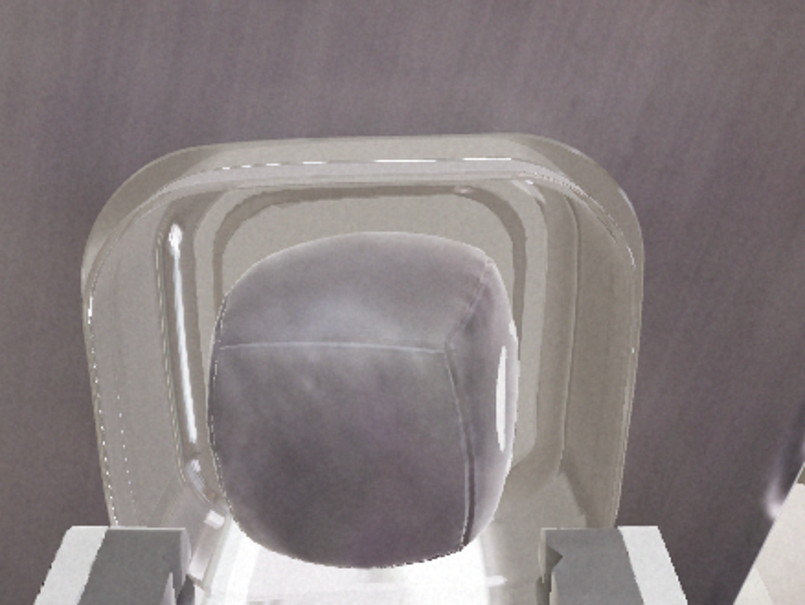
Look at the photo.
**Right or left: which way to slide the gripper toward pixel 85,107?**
left

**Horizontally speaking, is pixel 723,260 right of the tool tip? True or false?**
true

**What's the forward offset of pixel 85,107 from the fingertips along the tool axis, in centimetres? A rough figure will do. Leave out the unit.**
6

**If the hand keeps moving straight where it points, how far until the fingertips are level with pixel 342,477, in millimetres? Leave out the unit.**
14

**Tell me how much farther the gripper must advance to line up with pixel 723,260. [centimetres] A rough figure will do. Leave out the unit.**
6

